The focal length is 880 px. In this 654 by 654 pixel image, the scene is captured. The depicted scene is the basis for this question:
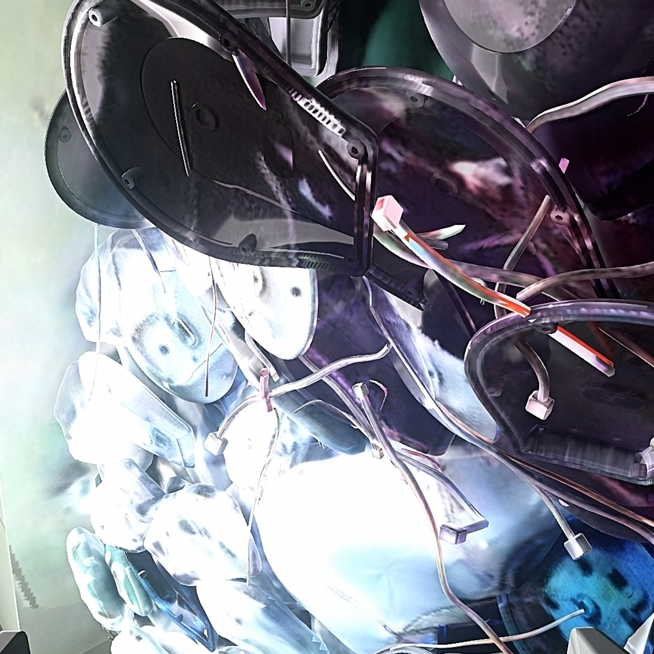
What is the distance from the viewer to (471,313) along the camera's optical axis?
0.298m

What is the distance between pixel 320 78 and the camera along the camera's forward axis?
1.580ft

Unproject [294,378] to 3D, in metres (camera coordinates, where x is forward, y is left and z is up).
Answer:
(0.442, 0.016, -0.026)

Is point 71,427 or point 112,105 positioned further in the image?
point 71,427

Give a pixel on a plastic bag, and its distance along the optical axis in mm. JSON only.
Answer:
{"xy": [119, 526], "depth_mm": 625}

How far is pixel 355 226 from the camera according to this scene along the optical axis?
0.250 metres

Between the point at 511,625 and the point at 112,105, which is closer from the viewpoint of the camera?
the point at 112,105

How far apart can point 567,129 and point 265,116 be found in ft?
0.298

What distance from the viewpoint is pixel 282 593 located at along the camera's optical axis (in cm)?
59.0

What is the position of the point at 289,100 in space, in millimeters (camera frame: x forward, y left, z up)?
(250, 11, 64)

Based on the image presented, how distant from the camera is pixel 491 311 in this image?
11.69 inches

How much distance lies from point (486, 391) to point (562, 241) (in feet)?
0.180

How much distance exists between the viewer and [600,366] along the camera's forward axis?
0.859ft

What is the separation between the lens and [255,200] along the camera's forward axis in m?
0.288

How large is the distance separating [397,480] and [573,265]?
0.716ft

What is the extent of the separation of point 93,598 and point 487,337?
59.7 cm

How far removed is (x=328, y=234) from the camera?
272 millimetres

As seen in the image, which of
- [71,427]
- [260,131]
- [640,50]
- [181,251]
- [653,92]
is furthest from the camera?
[71,427]
